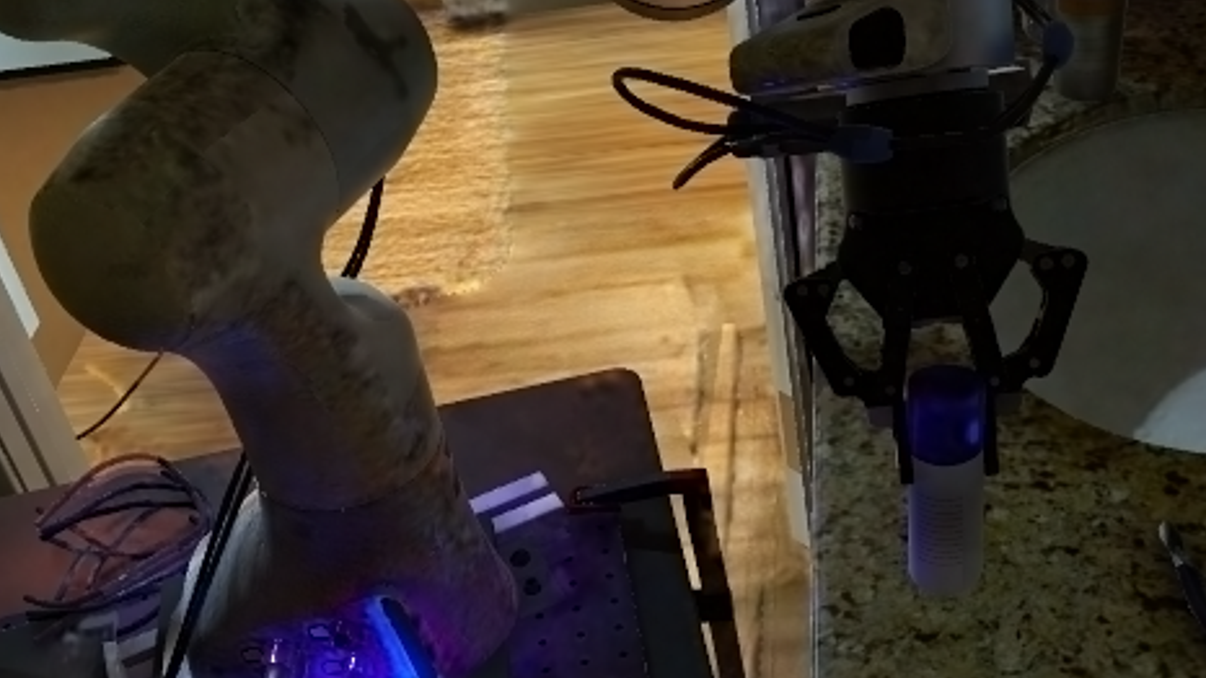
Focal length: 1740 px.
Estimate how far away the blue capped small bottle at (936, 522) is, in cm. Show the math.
Actual size ≈ 3.5 cm
Edge pixels: (909, 522), (982, 522)
Size in the image = 982 - 909 = 73 px
Distance from the camera = focal length × actual size / size in the image = 1740 × 3.5 / 73 = 83.4 cm
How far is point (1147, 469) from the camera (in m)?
1.007
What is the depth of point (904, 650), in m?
0.935
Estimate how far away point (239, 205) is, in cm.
79.6
